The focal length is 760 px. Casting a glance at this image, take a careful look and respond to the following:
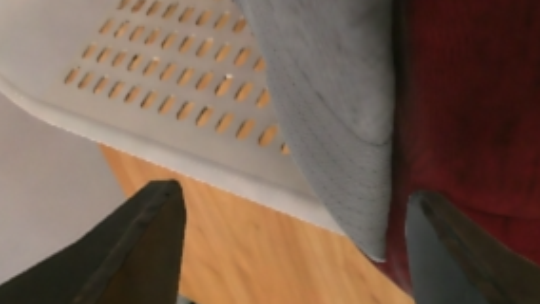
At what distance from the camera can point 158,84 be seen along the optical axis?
11.84 inches

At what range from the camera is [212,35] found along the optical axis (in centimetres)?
30.2

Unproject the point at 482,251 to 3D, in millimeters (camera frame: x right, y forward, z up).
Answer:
(30, 108, -14)

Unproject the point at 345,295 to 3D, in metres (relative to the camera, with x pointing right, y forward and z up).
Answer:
(0.052, 0.528, -0.100)

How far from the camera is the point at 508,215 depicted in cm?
15.8

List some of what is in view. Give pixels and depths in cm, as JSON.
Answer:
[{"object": "grey hat", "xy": [318, 37], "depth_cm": 15.9}]

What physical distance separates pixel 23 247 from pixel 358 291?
275mm

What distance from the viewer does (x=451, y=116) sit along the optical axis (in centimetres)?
14.4

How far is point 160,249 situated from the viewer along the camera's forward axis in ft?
0.42

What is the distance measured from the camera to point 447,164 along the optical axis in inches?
6.13

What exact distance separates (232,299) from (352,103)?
540 mm

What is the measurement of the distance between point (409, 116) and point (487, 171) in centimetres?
2.2

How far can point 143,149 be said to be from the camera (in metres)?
0.29

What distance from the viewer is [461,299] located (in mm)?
105
